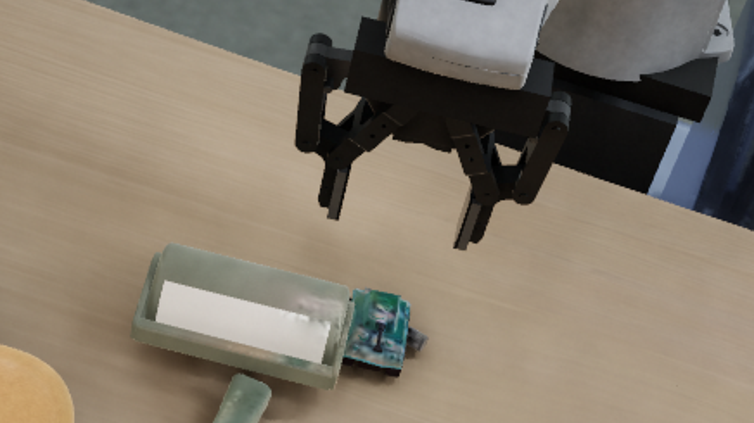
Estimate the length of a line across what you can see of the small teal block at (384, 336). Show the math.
Actual size: about 4.4 cm
Opposite edges: (376, 370), (394, 295)
Size in pixels = sqrt((394 - 376)^2 + (370 - 295)^2) = 77 px
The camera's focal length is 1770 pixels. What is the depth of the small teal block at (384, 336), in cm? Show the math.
Distance = focal length * actual size / size in pixels = 1770 * 4.4 / 77 = 101.1 cm
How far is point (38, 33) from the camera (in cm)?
113.2
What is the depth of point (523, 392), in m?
0.999
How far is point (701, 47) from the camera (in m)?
1.198
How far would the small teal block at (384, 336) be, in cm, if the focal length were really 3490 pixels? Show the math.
Distance = focal length * actual size / size in pixels = 3490 * 4.4 / 77 = 199.4 cm
